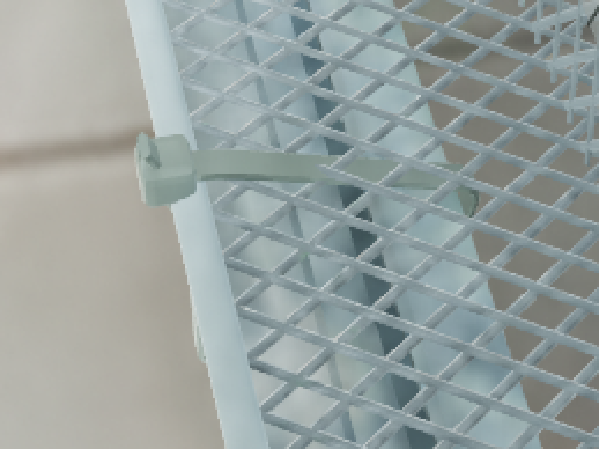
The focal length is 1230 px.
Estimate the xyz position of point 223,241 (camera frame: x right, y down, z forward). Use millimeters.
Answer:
(-8, 2, 137)

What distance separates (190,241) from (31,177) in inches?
2.66

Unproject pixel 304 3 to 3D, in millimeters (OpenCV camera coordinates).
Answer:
(1, -29, 165)

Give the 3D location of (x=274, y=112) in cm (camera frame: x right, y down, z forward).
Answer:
(-0.3, -1.2, 13.4)

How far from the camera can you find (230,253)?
0.125 meters

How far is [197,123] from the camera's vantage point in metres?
0.132

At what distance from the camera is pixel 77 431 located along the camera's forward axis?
165 millimetres

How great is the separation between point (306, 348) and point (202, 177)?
2.2cm

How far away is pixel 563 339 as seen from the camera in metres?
0.124

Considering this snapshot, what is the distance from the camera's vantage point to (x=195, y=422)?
167mm

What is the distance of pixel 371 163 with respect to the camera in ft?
0.443

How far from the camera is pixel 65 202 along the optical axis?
0.182 m

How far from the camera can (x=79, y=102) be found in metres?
0.190

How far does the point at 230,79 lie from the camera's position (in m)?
0.149
